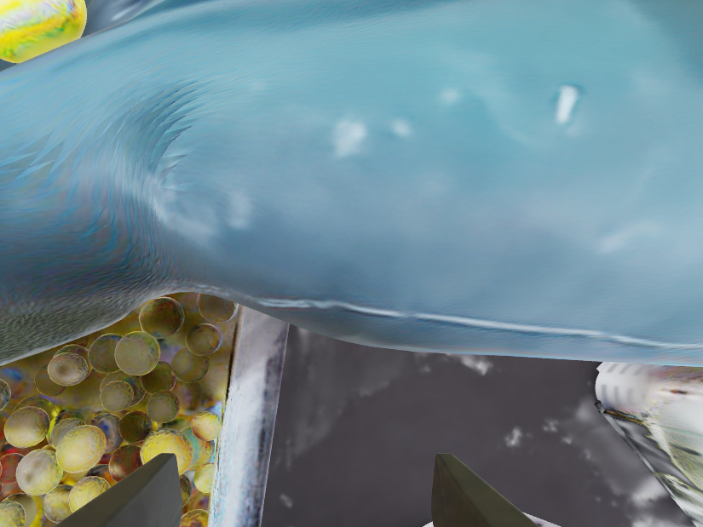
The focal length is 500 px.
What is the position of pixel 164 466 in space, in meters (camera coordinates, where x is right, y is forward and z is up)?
(-0.033, 0.084, -0.036)

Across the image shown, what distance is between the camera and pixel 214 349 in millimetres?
340

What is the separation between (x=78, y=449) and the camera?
0.921 ft

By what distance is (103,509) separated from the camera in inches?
2.62

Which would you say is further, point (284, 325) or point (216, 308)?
point (216, 308)

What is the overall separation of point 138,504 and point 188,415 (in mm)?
300

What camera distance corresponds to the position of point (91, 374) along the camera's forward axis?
343 millimetres

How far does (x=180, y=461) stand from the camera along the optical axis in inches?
11.91

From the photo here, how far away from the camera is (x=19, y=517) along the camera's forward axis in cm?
30.3

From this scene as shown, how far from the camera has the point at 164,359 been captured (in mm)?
346

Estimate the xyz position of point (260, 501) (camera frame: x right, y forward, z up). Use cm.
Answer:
(-4.8, 25.2, -12.4)

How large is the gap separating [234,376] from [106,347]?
0.10 meters

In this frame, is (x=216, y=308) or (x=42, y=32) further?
(x=216, y=308)

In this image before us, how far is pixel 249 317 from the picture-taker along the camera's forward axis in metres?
0.27

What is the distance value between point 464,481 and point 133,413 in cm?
29.6

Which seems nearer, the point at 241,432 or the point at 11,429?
the point at 241,432

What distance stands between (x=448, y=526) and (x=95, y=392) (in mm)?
331
